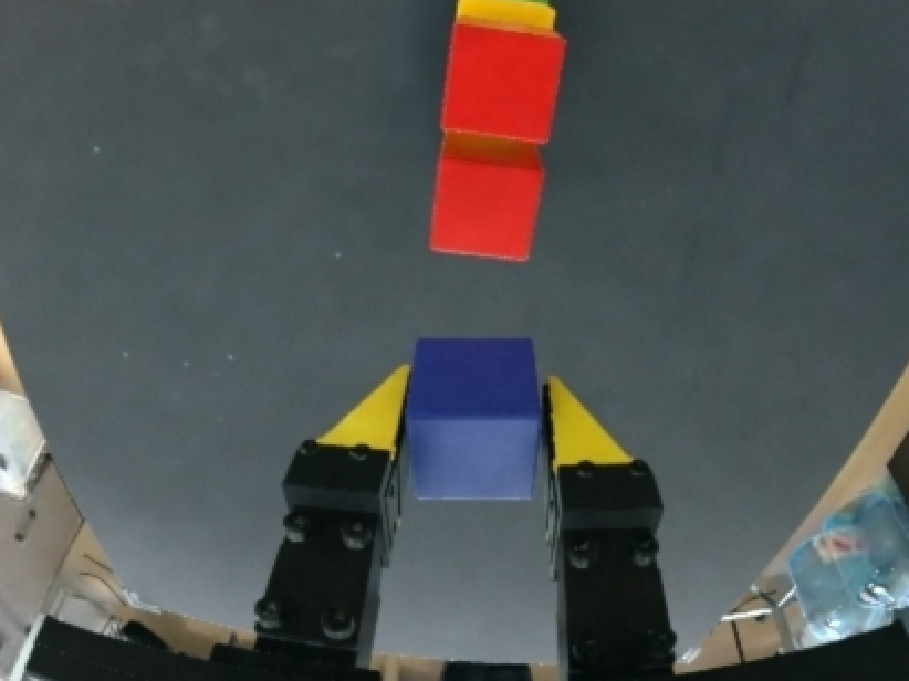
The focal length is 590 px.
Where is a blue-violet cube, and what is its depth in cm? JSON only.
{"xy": [461, 392], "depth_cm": 13.1}
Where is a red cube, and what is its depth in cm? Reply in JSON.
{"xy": [507, 60], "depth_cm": 15.0}
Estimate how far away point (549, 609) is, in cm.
50.5
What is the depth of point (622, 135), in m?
0.281
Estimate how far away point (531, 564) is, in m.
0.462
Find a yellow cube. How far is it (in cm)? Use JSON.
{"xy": [512, 7], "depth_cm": 17.0}
